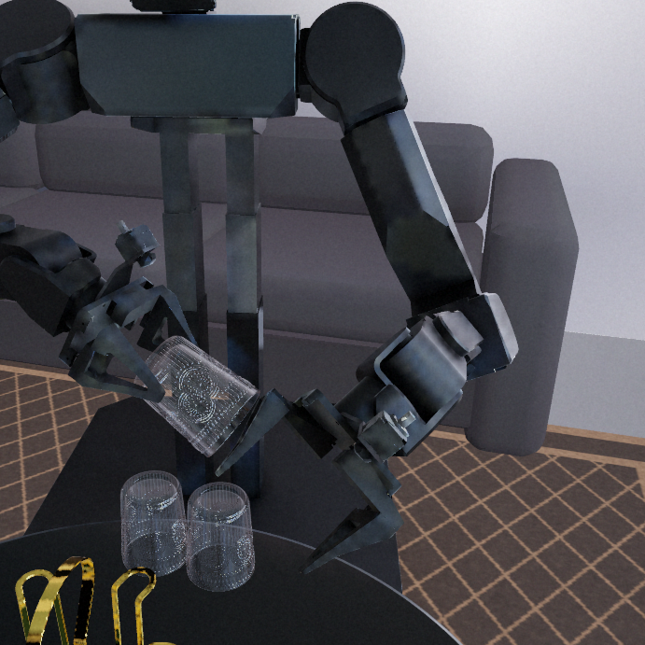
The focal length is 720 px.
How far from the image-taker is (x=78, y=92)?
90.1cm

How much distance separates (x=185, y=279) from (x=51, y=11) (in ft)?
1.34

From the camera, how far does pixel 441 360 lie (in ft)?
1.97

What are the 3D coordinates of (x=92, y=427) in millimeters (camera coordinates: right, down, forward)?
(-467, 215, 1443)

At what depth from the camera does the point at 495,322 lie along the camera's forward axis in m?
0.78

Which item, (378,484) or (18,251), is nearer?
(378,484)

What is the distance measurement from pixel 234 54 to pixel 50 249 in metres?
0.34

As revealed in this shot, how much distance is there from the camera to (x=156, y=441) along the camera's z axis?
1.41m

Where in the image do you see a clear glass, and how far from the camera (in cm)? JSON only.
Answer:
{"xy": [229, 512], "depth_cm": 76.5}

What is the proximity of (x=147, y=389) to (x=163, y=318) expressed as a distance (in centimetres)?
8.9

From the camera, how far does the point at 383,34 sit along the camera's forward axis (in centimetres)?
84.3

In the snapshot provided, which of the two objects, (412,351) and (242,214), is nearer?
(412,351)

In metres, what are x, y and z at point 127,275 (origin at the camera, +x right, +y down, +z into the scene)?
(-0.183, -0.044, 0.670)

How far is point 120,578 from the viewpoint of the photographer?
0.58 metres

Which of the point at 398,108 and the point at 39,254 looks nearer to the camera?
the point at 39,254

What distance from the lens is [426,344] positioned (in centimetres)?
60.0

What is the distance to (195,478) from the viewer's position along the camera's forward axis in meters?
1.24

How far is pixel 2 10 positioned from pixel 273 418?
0.66 m
